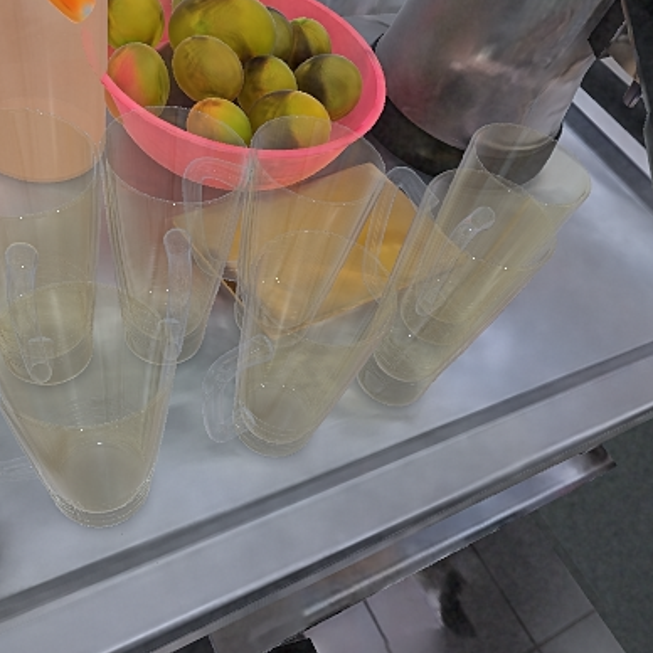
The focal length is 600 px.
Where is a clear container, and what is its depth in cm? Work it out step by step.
Position in the image: (184, 286)
Edge pixels: (106, 214), (230, 248)
Size in pixels = sqrt((230 - 106)^2 + (248 - 214)^2) = 129 px
True size: about 7.5 cm
Depth = focal length * true size / size in pixels = 600 * 7.5 / 129 = 34.9 cm
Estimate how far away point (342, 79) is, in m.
0.56
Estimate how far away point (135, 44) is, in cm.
50.7
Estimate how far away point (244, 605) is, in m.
0.37
